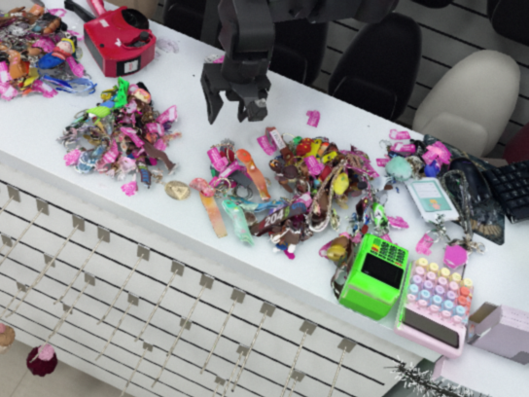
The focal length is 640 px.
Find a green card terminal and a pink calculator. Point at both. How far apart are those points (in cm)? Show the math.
Green card terminal: pixel (386, 264), depth: about 107.3 cm
Pink calculator: pixel (436, 306), depth: about 105.2 cm
Gap across the image: about 10.3 cm
Depth gap = 107.3 - 105.2 = 2.1 cm
Total distance = sqrt(gap across the image^2 + depth gap^2) = sqrt(10.3^2 + 2.1^2) = 10.5 cm
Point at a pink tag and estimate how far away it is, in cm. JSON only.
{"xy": [452, 259], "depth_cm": 114.3}
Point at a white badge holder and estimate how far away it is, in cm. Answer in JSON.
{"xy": [428, 205], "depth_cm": 118.4}
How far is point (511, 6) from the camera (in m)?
1.900
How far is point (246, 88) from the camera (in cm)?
102.7
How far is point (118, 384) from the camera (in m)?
1.910
